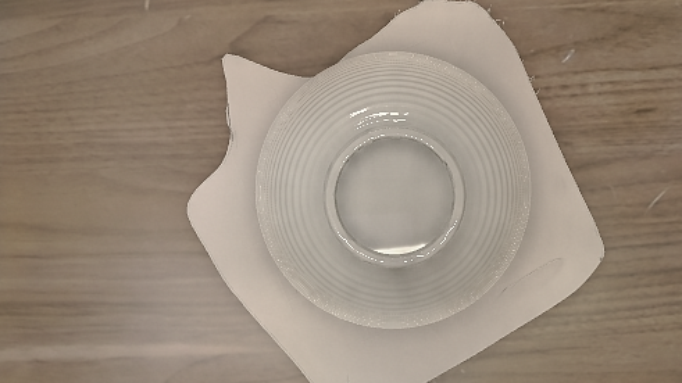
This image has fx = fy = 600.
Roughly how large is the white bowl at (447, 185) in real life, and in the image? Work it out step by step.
Real span ~ 12.9 cm
Edge pixels: (393, 51), (393, 328)
Span in the image = 328 - 51 = 277 px
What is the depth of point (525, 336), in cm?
31.2
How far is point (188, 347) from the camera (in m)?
0.307
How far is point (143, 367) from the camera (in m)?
0.306
